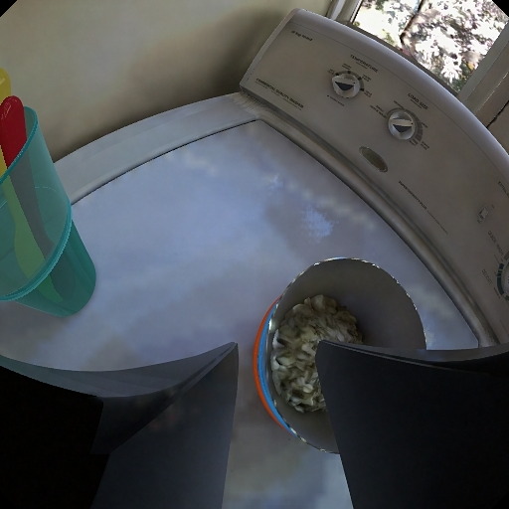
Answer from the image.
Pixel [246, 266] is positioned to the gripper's left.
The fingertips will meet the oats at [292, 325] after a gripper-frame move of 1.8 cm to the right, 4.4 cm down and 6.0 cm forward.
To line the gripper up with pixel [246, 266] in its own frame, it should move 1.7 cm to the left and 3.3 cm down.
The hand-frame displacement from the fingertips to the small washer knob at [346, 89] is 11.8 cm to the right, 15.9 cm up and 27.3 cm forward.
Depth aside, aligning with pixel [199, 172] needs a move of 7.0 cm to the left and 4.1 cm up.
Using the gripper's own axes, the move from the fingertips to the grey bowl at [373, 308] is 8.5 cm to the right, 4.2 cm down and 7.1 cm forward.
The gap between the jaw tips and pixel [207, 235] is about 15.1 cm.
